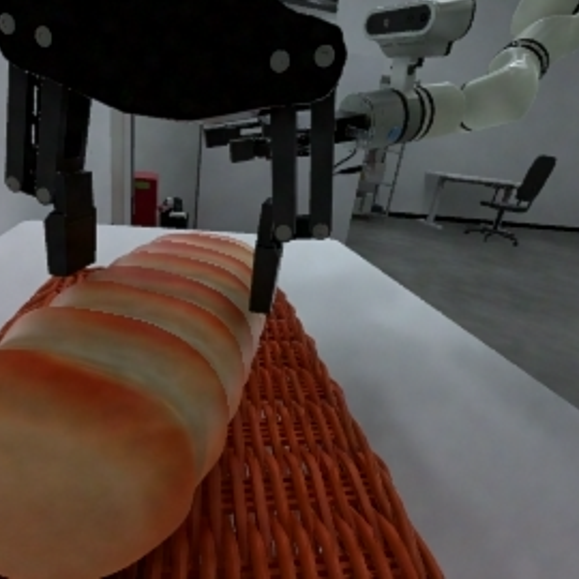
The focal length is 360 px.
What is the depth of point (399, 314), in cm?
45.6
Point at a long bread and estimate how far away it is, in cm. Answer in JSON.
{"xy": [99, 423], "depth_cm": 6.3}
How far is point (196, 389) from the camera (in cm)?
7.9
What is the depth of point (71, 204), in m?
0.112
